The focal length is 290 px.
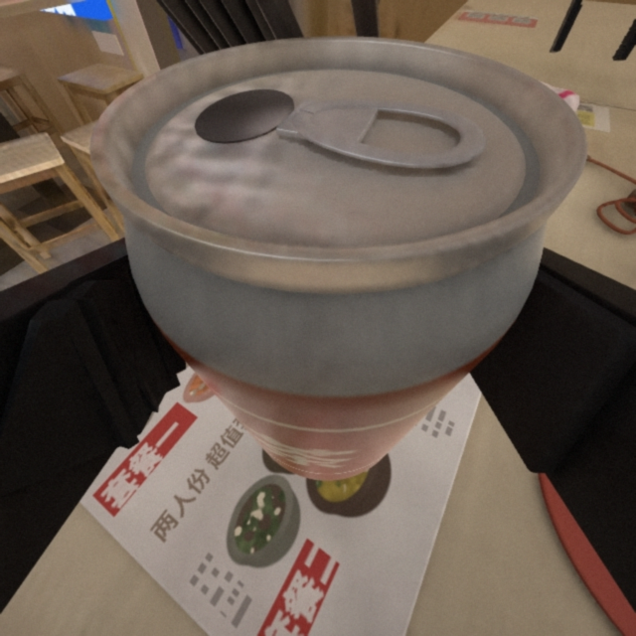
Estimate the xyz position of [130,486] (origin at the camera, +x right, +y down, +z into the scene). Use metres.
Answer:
(-0.112, 0.100, 0.173)

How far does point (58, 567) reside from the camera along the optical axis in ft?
0.503

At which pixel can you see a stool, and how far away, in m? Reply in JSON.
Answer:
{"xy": [94, 82], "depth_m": 1.351}

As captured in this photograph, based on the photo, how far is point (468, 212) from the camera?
0.096 ft

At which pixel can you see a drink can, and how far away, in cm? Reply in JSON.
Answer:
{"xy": [244, 215], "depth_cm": 2.9}

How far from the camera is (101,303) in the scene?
4.3cm

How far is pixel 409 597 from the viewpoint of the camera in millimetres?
146

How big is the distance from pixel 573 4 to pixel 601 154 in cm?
19.9

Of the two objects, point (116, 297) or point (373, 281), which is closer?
point (373, 281)

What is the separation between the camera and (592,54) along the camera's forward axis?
0.634m

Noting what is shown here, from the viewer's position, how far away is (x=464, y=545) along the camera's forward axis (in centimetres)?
15.9

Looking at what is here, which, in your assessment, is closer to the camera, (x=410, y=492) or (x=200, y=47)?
(x=200, y=47)

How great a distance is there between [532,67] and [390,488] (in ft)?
2.730

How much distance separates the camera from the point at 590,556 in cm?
15.2

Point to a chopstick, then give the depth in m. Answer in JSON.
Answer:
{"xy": [207, 18], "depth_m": 0.098}

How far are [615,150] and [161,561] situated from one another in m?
0.657

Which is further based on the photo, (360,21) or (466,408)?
(466,408)

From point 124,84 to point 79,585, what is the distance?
1.915 meters

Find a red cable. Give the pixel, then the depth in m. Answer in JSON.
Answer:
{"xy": [632, 196], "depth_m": 0.315}

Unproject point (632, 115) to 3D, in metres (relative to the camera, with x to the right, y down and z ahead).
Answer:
(0.499, -0.321, 0.462)

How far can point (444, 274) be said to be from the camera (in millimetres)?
24
